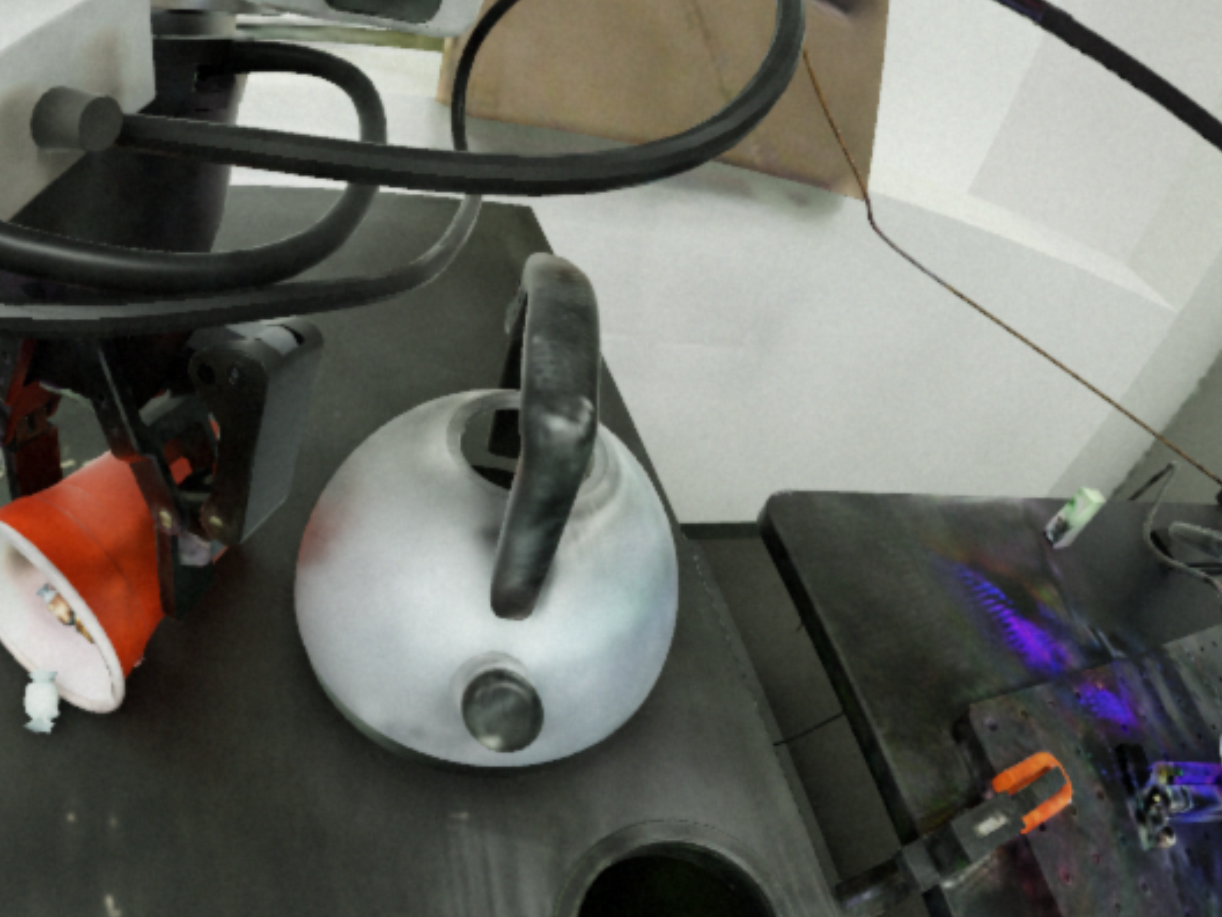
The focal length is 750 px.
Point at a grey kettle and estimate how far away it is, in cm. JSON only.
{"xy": [505, 593], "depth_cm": 19.3}
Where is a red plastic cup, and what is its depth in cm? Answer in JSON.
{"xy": [96, 566], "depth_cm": 18.7}
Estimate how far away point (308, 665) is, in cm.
25.2
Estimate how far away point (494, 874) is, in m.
0.217
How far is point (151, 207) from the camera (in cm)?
14.3
